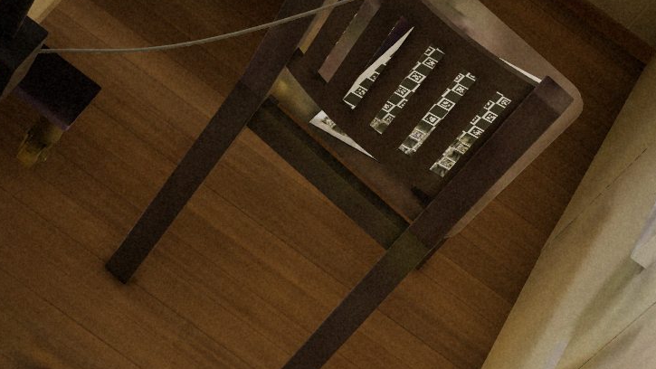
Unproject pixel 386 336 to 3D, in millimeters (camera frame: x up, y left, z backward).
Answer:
(-233, -90, -2973)

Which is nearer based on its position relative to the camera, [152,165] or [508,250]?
[152,165]

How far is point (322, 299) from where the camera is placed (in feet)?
9.704

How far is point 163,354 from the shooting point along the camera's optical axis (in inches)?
109.55

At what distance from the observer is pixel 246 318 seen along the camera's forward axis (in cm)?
287.8

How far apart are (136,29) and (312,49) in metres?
0.792

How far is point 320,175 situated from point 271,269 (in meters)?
0.439

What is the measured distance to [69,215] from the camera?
9.314ft

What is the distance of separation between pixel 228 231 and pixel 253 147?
0.171 m

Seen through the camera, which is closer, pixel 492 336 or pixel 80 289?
pixel 80 289

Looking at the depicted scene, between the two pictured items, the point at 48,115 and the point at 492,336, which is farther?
the point at 492,336

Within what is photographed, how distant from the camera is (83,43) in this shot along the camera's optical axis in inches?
118.95

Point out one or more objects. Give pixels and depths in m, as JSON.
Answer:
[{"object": "chair", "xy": [287, 69], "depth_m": 2.522}]

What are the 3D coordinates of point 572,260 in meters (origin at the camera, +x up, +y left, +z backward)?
(-0.113, -0.366, -2.918)

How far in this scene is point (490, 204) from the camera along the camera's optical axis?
3213 mm

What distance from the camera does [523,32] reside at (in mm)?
3470

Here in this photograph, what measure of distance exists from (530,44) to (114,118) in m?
0.857

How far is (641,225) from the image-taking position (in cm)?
264.5
